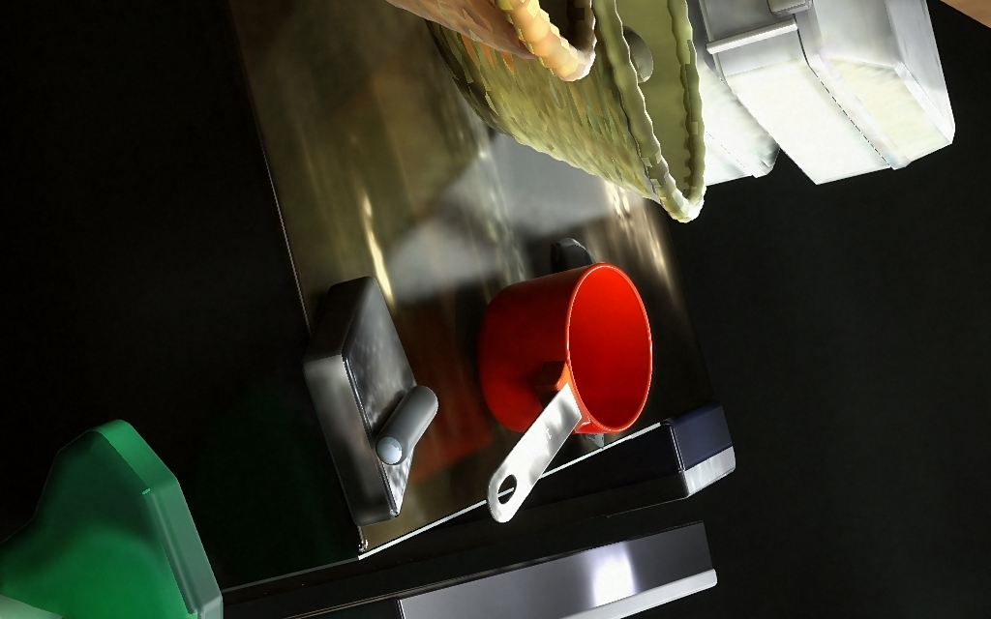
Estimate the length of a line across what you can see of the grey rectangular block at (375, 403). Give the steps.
Actual span ≈ 6.5 cm
Endpoints: (335, 284), (405, 490)
Span in pixels = √((405 - 335)² + (490 - 284)²) = 218 px
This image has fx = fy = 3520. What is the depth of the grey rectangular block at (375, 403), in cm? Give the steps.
Depth = focal length · actual span / span in pixels = 3520 · 6.5 / 218 = 105.0 cm
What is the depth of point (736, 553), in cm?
160.7
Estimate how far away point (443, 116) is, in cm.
121.1
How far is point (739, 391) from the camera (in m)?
1.608
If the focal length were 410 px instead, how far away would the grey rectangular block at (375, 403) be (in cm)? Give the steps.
Depth = focal length · actual span / span in pixels = 410 · 6.5 / 218 = 12.2 cm
